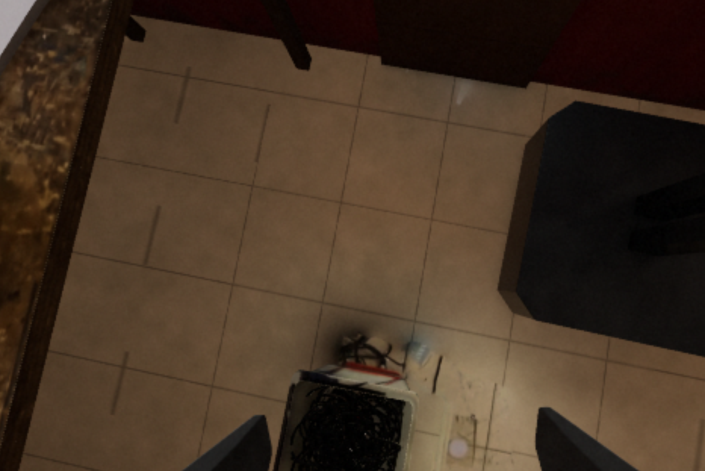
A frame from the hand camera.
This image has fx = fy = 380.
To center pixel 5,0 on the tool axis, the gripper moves 0.30 m to the left and 0.16 m up.
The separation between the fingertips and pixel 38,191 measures 0.33 m.
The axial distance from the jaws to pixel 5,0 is 0.25 m.
